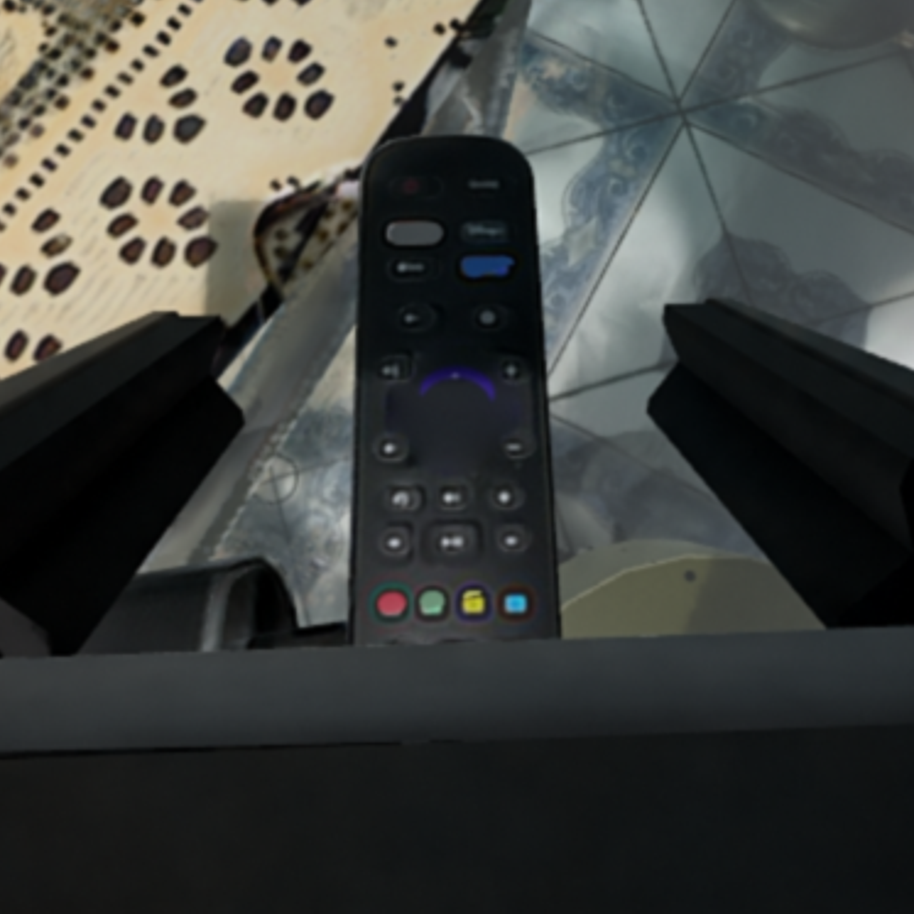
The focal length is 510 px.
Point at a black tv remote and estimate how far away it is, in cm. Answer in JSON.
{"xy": [471, 393], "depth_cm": 12.8}
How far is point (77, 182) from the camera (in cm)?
15.1
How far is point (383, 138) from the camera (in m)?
0.154
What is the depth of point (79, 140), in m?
0.152
